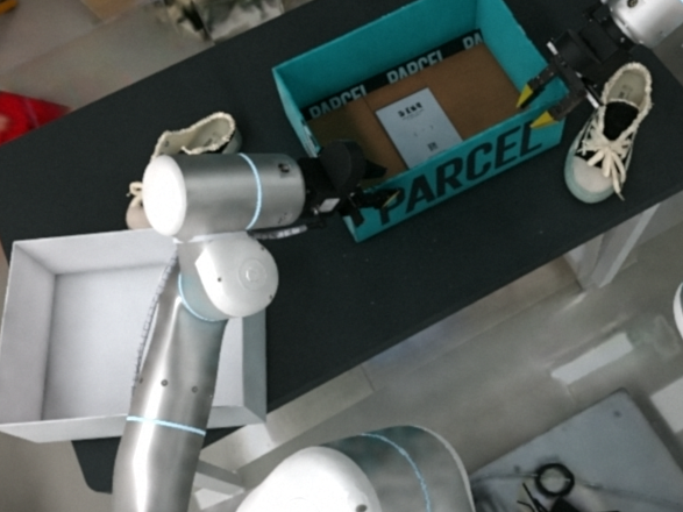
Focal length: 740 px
Query: What margin of depth does point (504, 261) have over point (232, 270)?
Result: 0.30 metres farther.
Query: Q: distance between point (602, 66) and point (49, 229)?
Result: Around 0.98 metres.
Query: what is distance of point (485, 155) to the camera
Result: That's 1.20 metres.
Query: Point (184, 225) or point (49, 229), which one's closer?
Result: The nearer one is point (184, 225).
Query: Distance of point (602, 66) from the lens?
Result: The depth is 1.06 metres.
Query: what depth is point (460, 282) at
Result: Approximately 1.22 metres.
